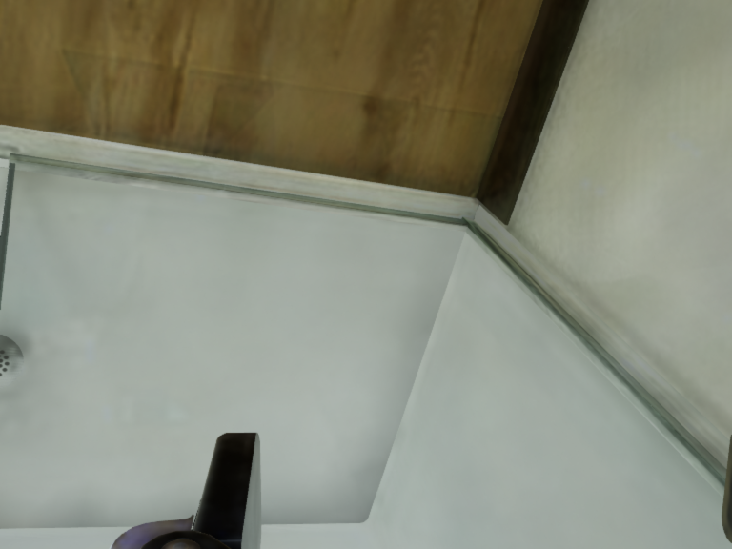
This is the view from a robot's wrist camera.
(1) How much more distant than the spot at pixel (677, 74) is the spot at pixel (440, 16) in mm? Return JSON.
Solution: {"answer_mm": 250}
(2) Between the spot at pixel (427, 31) and the spot at pixel (677, 350), which is at greater depth? Return JSON.
Solution: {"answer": "spot at pixel (427, 31)"}
(3) Checking: how far is the spot at pixel (677, 74) from the spot at pixel (707, 229) in mm? Return JSON.
Solution: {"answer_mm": 212}
(4) From the camera, how far is the spot at pixel (707, 229) in mm? Return JSON.
Solution: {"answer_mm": 1007}
(5) How far is the spot at pixel (677, 350) to the spot at pixel (440, 16) in mm? Return JSON.
Solution: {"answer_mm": 630}
(6) What's the distance to the spot at pixel (622, 349) from the camera position in mm? Return JSON.
Solution: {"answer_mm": 1120}
